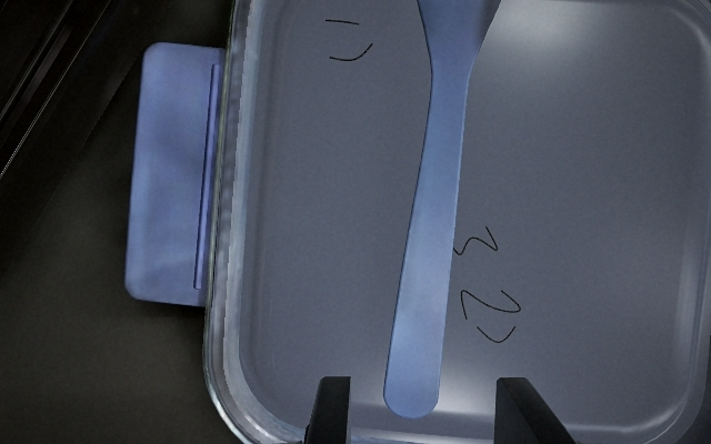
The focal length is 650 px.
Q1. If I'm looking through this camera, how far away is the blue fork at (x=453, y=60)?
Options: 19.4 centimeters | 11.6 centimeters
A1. 19.4 centimeters

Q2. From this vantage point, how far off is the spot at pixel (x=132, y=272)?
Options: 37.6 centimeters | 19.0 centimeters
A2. 19.0 centimeters

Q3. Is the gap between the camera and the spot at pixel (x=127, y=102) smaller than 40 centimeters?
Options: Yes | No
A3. Yes

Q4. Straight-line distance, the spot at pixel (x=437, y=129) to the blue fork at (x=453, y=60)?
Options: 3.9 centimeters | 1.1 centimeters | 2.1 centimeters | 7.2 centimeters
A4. 2.1 centimeters

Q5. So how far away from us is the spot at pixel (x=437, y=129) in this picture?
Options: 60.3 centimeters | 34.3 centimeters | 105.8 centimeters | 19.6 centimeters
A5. 19.6 centimeters

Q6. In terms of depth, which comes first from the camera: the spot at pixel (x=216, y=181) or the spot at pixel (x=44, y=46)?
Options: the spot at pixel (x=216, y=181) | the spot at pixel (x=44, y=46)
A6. the spot at pixel (x=44, y=46)

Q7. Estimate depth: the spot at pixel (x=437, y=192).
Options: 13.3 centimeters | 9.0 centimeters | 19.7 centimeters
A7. 19.7 centimeters

